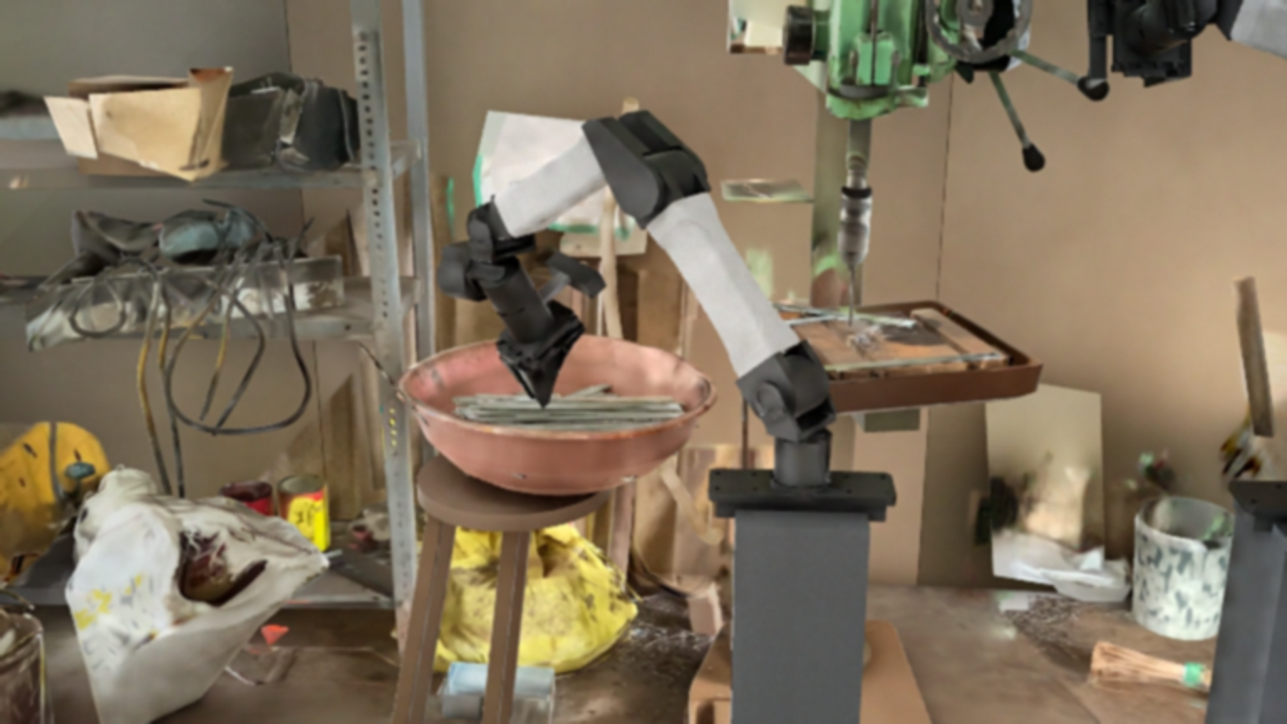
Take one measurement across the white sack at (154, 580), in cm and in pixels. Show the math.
Actual size ~ 37.1 cm
Edges: (82, 509), (233, 658)
Apparent size = sqrt((233 - 82)**2 + (658 - 509)**2) = 212 px
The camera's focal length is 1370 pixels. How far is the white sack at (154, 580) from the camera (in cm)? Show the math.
Distance from the camera = focal length * actual size / apparent size = 1370 * 37.1 / 212 = 239.8 cm
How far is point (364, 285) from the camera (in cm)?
267.4
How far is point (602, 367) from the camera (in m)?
2.082
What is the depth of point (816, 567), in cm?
143.2
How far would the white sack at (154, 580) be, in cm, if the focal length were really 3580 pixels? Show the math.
Distance from the camera = focal length * actual size / apparent size = 3580 * 37.1 / 212 = 626.5 cm
